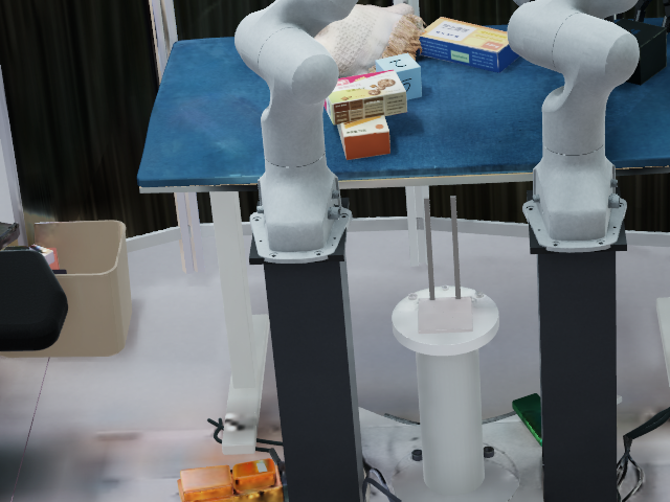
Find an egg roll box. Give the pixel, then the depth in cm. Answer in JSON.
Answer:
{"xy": [363, 137], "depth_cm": 408.6}

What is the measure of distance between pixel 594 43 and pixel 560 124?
0.183 m

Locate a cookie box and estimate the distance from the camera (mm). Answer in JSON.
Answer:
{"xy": [378, 92], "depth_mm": 4128}

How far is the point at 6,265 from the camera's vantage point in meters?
4.349

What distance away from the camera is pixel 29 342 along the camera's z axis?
4.153 meters

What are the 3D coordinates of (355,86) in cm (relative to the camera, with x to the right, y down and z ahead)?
(4.0, -32.2, 415.7)

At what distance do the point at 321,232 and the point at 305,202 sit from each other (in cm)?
6.2

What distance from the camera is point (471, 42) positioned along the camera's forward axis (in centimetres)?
439.0

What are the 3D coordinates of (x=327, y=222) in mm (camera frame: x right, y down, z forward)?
(-14, -52, 3824)

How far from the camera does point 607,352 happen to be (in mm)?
3960

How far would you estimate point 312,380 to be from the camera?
4.024 metres

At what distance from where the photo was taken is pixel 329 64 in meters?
3.649

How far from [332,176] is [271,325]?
314 mm

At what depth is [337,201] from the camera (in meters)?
3.903

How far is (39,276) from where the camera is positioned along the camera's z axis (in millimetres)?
4302

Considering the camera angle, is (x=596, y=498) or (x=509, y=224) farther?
(x=509, y=224)

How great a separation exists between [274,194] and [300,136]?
4.76 inches
